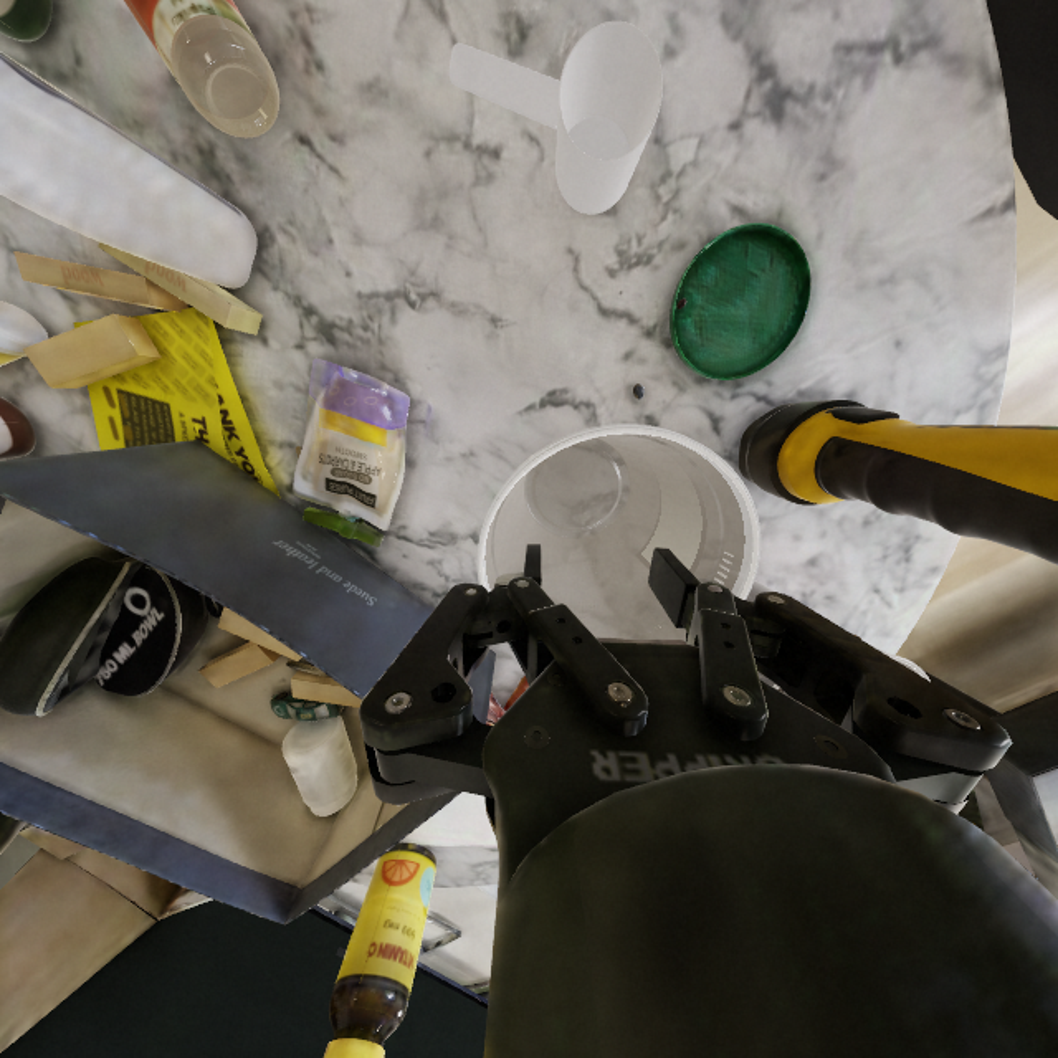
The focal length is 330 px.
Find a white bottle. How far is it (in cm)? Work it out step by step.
Location: (121, 209)
Edge pixels: (79, 233), (139, 142)
Size in the image = √((139 − 79)² + (233 − 142)²) = 109 px
True size ≈ 5.0 cm
Distance = focal length × true size ÷ size in the image = 330 × 5.0 ÷ 109 = 15.1 cm
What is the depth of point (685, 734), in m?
0.070
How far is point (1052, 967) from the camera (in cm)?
2.6
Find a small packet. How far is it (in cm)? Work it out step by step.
Location: (346, 458)
Edge pixels: (342, 517), (365, 375)
Size in the image = √((365 − 342)² + (517 − 375)²) = 144 px
True size ≈ 11.0 cm
Distance = focal length × true size ÷ size in the image = 330 × 11.0 ÷ 144 = 25.2 cm
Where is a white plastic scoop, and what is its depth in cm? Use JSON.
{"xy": [615, 80], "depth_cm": 16.5}
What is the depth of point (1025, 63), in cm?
18.8
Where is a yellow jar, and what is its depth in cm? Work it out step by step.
Location: (405, 876)
Edge pixels: (352, 933), (418, 955)
Size in the image = √((418 − 352)² + (955 − 933)²) = 70 px
True size ≈ 7.9 cm
Distance = focal length × true size ÷ size in the image = 330 × 7.9 ÷ 70 = 37.2 cm
